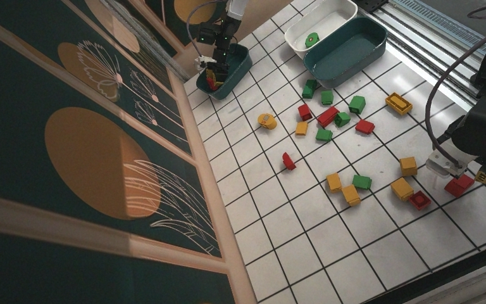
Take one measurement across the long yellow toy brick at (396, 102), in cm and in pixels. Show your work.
Actual span ≈ 6.8 cm
Opposite edges: (389, 96), (408, 111)
Span in the image = sqrt((408 - 389)^2 + (111 - 96)^2) = 24 px
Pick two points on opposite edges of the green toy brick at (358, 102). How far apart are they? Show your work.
Actual span ≈ 5.4 cm
Opposite edges: (353, 113), (361, 96)
Span in the image = sqrt((361 - 353)^2 + (113 - 96)^2) = 19 px
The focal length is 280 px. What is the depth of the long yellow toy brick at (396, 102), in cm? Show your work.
Depth = focal length * actual span / span in the image = 280 * 6.8 / 24 = 79.3 cm
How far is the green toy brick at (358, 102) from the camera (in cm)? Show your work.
Depth = focal length * actual span / span in the image = 280 * 5.4 / 19 = 79.6 cm
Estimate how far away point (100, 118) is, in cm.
60.5
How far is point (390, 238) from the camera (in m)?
0.653
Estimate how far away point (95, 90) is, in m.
0.655
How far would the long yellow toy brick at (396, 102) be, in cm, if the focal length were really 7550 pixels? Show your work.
Depth = focal length * actual span / span in the image = 7550 * 6.8 / 24 = 2139.2 cm
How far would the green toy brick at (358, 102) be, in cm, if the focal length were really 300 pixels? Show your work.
Depth = focal length * actual span / span in the image = 300 * 5.4 / 19 = 85.3 cm
